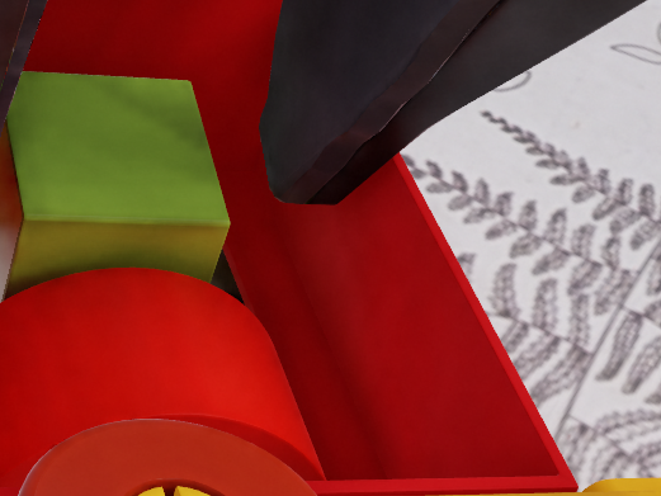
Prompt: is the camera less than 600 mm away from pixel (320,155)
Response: yep

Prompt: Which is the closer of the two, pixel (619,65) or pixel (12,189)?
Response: pixel (12,189)

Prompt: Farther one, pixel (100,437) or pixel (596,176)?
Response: pixel (596,176)

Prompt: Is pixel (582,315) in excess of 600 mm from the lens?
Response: nope

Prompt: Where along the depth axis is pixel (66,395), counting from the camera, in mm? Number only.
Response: 218

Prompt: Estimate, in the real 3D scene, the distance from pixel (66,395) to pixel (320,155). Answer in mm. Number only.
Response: 41

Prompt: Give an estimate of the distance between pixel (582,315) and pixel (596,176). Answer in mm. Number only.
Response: 31

